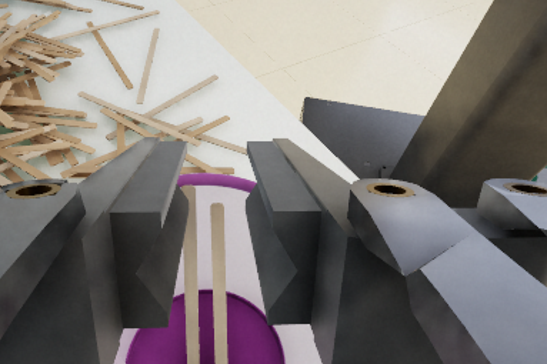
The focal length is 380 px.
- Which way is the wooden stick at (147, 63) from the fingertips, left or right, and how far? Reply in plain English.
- The left/right gap between the gripper fingers and the wooden stick at (147, 63) measures 0.058 meters left.
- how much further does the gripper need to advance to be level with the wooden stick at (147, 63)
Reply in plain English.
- Along where the gripper points, the separation between its tips and the wooden stick at (147, 63) is 0.249 meters.
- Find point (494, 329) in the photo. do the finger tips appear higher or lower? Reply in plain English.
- The finger tips are higher in the photo.
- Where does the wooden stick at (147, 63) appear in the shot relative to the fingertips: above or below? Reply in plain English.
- In the shot, the wooden stick at (147, 63) is above the fingertips.
